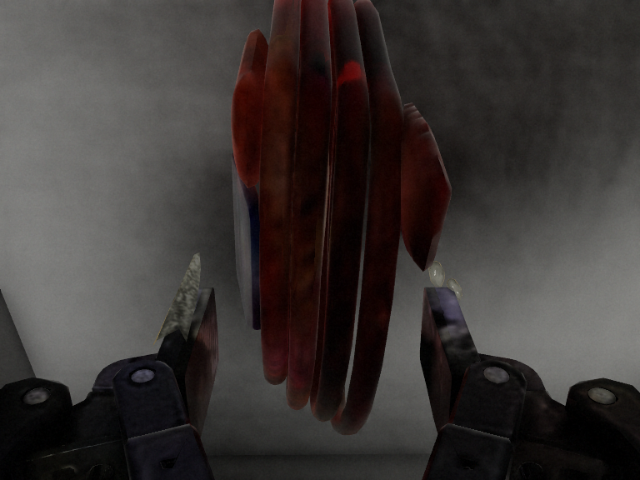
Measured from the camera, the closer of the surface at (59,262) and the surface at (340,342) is the surface at (340,342).
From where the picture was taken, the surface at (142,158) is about 28.3 cm away.
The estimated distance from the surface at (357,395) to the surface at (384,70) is 7.5 cm.
